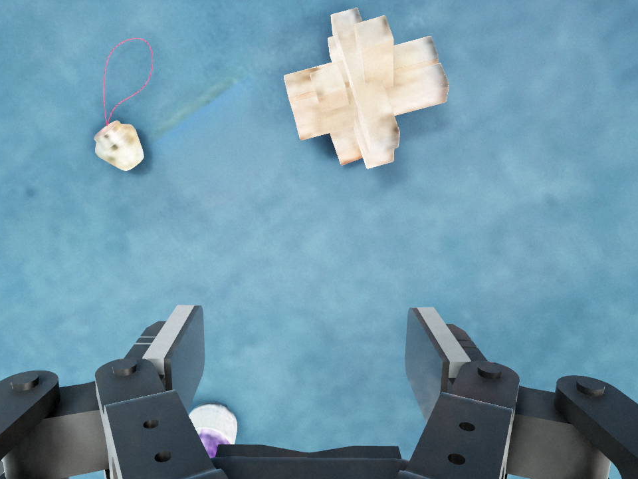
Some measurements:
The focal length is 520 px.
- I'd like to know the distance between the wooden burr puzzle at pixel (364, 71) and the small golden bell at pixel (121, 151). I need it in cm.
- Straight line: 13.0 cm.
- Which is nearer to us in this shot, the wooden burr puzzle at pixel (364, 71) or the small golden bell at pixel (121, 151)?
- The wooden burr puzzle, I think.
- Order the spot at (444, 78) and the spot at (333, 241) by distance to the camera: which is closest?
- The spot at (444, 78) is closer to the camera.
